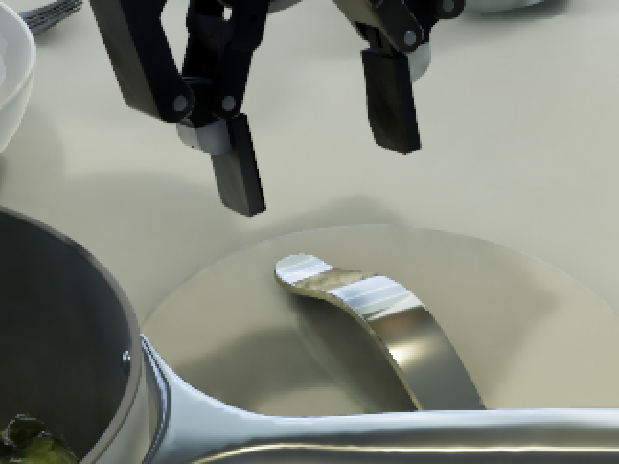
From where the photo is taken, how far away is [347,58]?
1031 millimetres

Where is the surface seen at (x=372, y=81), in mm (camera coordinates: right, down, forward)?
(23, -55, 751)

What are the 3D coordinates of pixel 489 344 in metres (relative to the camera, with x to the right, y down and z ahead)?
(0.071, 0.044, 0.797)

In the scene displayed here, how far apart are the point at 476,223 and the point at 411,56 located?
0.18 metres

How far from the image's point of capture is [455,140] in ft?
3.16

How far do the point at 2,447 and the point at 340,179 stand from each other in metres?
0.30

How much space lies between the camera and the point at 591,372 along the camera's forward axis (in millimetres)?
785

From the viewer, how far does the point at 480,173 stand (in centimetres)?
94.0

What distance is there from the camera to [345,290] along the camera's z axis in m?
0.79

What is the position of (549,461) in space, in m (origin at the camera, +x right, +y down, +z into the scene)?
(0.068, 0.065, 0.573)

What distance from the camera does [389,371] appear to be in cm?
78.2

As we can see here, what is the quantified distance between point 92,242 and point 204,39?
20.3 centimetres

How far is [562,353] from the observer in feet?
2.61

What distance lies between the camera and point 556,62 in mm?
1030

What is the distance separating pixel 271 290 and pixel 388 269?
50mm

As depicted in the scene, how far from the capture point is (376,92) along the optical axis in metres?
0.75

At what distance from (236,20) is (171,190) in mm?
244
